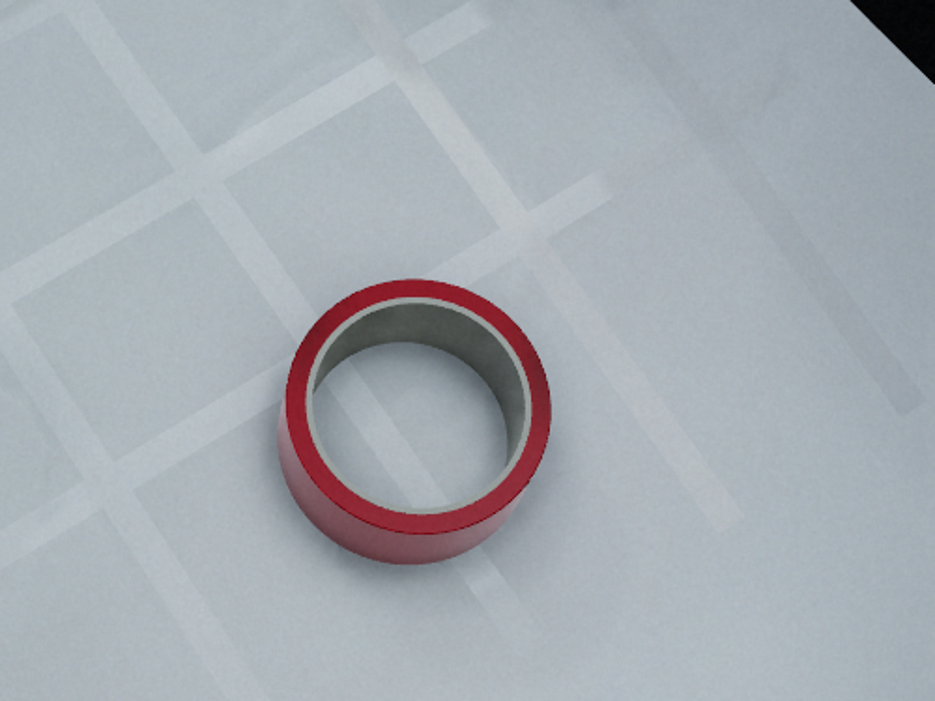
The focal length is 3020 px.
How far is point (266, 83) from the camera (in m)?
1.16
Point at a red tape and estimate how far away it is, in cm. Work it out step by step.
Pixel: (502, 359)
Endpoints: (347, 549), (474, 293)
Apparent size = sqrt((474 - 347)^2 + (549 - 293)^2) = 286 px
Physical size: about 10.3 cm
Depth = focal length * physical size / apparent size = 3020 * 10.3 / 286 = 108.8 cm
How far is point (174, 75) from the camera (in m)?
1.16
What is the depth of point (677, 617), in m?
1.11
